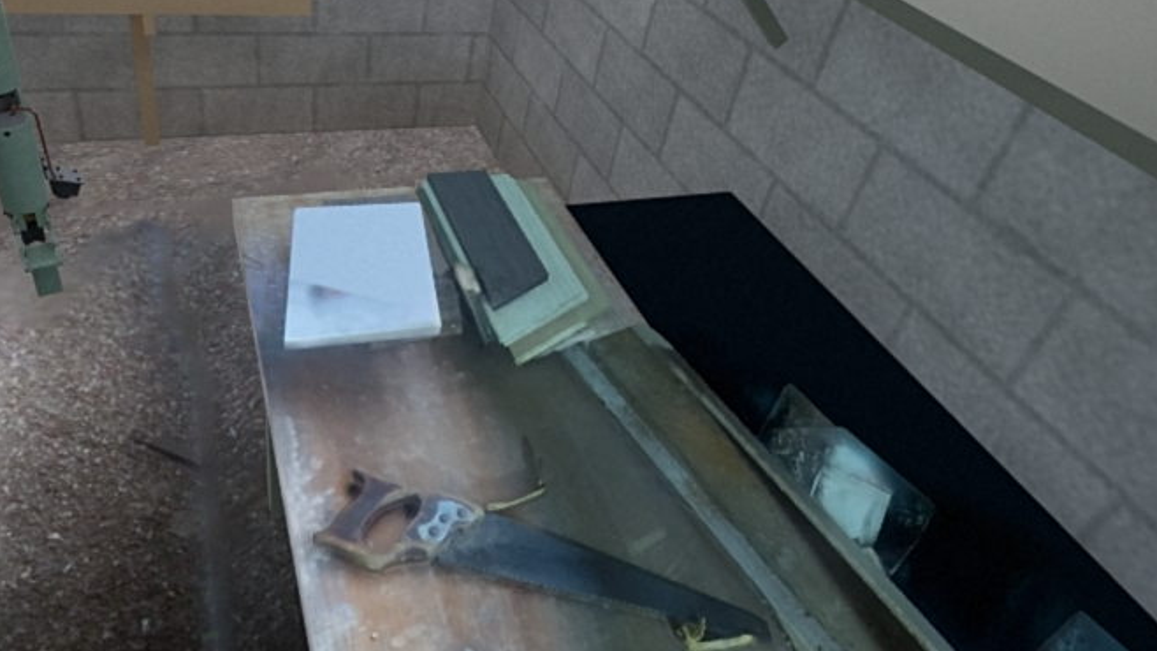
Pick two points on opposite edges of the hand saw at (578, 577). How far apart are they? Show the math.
Physical size ≈ 47.4 cm
Edge pixels: (337, 514), (768, 628)
Apparent size = √((768 - 337)² + (628 - 514)²) = 446 px
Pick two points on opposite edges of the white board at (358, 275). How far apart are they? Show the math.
Physical size ≈ 19.2 cm
Edge pixels: (288, 279), (432, 271)
Apparent size = √((432 - 288)² + (279 - 271)²) = 144 px
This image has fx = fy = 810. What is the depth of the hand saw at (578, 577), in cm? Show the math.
Distance = focal length × physical size / apparent size = 810 × 47.4 / 446 = 86.1 cm
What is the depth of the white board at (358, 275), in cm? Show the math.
Distance = focal length × physical size / apparent size = 810 × 19.2 / 144 = 108.0 cm
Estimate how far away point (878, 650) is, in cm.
81.1
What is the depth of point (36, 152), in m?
0.745
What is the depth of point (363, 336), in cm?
98.9
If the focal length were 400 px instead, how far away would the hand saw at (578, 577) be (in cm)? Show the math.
Distance = focal length × physical size / apparent size = 400 × 47.4 / 446 = 42.5 cm
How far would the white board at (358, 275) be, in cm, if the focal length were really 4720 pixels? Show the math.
Distance = focal length × physical size / apparent size = 4720 × 19.2 / 144 = 629.3 cm
